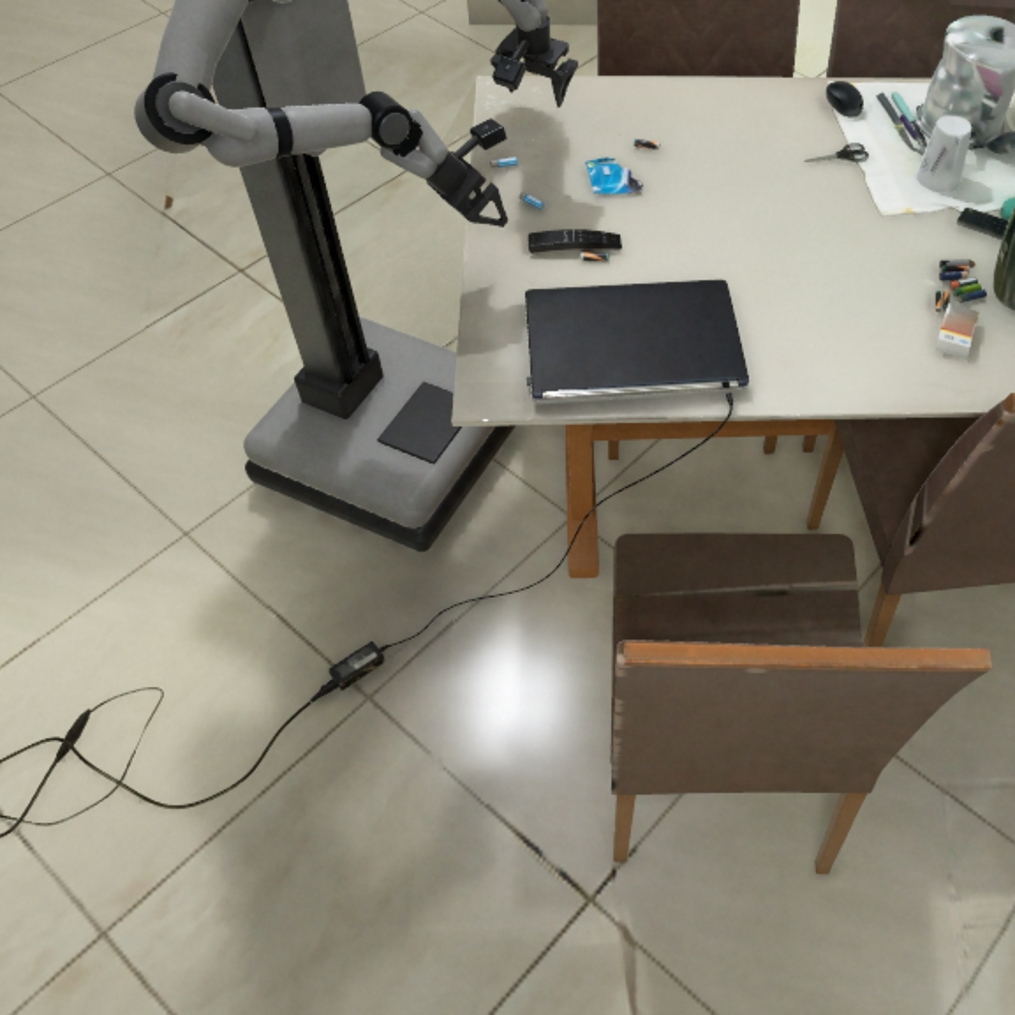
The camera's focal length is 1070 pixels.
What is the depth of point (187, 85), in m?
1.349
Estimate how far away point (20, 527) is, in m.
2.458
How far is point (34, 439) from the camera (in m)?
2.607
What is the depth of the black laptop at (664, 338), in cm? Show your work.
Physical span: about 34.1 cm
Endpoints: (528, 346), (740, 335)
Span in pixels = sqrt((740 - 528)^2 + (346 - 335)^2) = 212 px
Depth = focal length * physical span / span in pixels = 1070 * 34.1 / 212 = 172.1 cm
